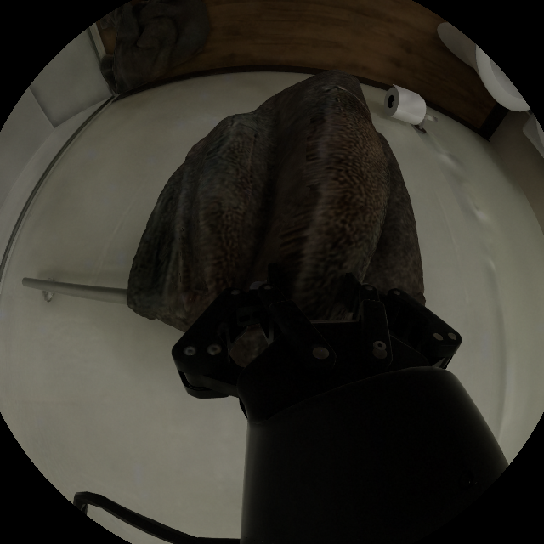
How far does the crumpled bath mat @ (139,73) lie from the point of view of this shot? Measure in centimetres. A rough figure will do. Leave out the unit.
55
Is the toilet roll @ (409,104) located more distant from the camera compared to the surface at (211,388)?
Yes.
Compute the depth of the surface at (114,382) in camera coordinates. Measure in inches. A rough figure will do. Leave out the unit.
9
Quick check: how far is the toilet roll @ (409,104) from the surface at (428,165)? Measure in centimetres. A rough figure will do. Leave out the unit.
21
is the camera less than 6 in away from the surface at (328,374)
Yes.
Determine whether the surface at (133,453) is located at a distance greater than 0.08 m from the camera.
Yes.
